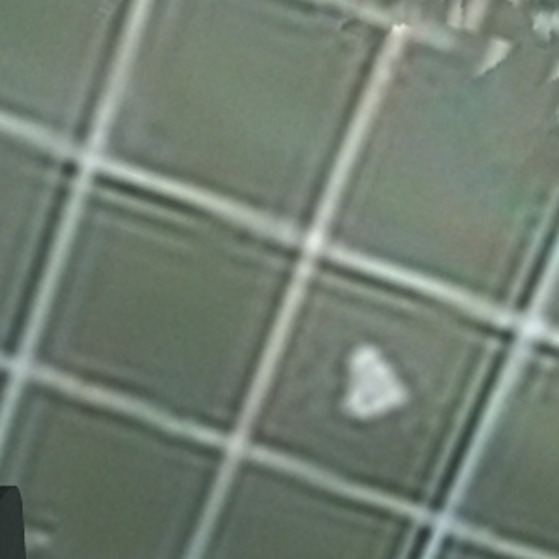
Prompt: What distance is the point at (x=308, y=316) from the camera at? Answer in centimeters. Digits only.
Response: 20.8

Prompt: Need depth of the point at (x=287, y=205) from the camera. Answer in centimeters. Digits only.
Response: 20.4

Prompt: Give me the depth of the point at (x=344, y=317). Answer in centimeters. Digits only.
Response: 20.8

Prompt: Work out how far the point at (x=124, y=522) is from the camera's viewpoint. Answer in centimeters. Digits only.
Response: 21.7

